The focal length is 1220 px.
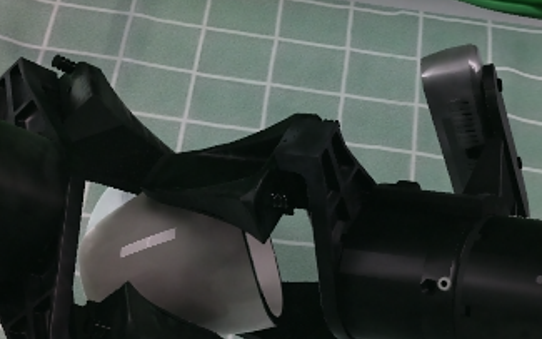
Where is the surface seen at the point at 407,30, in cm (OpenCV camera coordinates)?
(9.1, -9.2, 81.1)

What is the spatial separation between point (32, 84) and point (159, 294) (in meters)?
0.099

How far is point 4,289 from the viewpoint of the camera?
0.468 metres

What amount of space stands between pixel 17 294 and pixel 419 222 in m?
0.153

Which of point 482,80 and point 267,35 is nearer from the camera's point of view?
point 482,80

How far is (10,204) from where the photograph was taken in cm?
44.0

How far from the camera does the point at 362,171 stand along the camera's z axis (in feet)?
1.565

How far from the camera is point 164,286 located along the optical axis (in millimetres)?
497

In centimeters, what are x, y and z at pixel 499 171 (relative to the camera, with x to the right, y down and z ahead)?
(9.1, 0.1, 48.4)

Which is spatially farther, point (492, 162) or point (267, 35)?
point (267, 35)

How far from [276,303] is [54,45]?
0.993 ft

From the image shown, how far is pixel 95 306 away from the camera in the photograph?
45.6 cm

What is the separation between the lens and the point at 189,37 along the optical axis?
791 millimetres

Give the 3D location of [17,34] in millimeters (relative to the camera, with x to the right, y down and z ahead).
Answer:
(-158, -84, 777)

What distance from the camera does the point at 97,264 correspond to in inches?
20.07

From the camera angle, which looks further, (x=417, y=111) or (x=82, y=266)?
(x=417, y=111)

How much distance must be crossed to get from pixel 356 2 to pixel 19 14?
0.219 m

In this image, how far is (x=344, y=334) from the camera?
480mm

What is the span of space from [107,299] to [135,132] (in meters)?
0.097

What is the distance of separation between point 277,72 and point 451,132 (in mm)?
286

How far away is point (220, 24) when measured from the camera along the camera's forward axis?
31.52 inches
